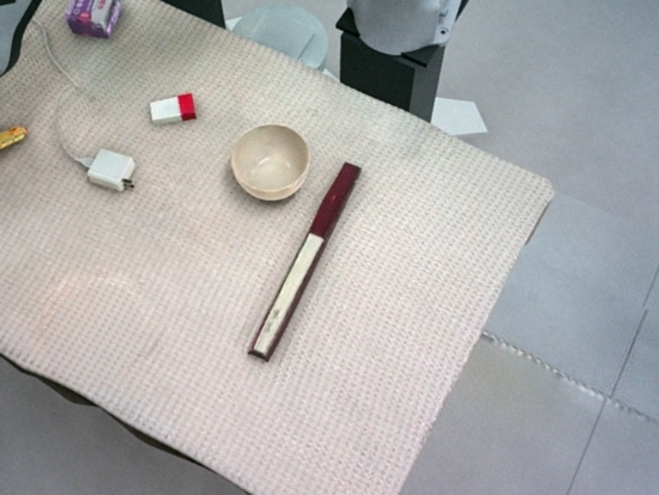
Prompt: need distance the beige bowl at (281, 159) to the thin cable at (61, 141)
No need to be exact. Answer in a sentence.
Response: As the crow flies, the beige bowl at (281, 159) to the thin cable at (61, 141) is 0.3 m.

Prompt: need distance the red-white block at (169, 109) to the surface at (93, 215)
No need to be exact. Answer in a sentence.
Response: As the crow flies, the red-white block at (169, 109) to the surface at (93, 215) is 0.2 m.

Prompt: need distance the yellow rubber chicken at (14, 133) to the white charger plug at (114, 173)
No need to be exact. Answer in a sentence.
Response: As the crow flies, the yellow rubber chicken at (14, 133) to the white charger plug at (114, 173) is 0.2 m.

